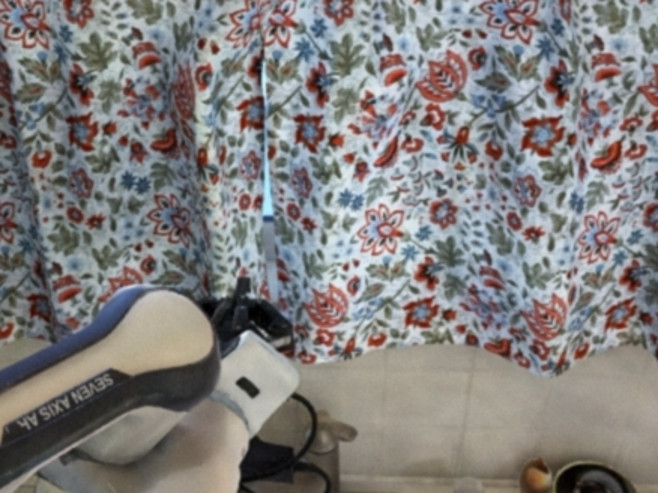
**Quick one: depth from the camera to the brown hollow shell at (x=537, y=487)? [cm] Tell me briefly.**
Maybe 127.5 cm.

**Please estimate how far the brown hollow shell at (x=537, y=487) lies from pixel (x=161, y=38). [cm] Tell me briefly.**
It's about 78.8 cm.

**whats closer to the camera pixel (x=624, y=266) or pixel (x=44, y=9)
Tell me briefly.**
Pixel (x=44, y=9) is closer to the camera.

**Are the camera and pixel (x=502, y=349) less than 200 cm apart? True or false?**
true

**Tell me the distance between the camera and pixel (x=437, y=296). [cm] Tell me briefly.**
Roughly 108.6 cm.

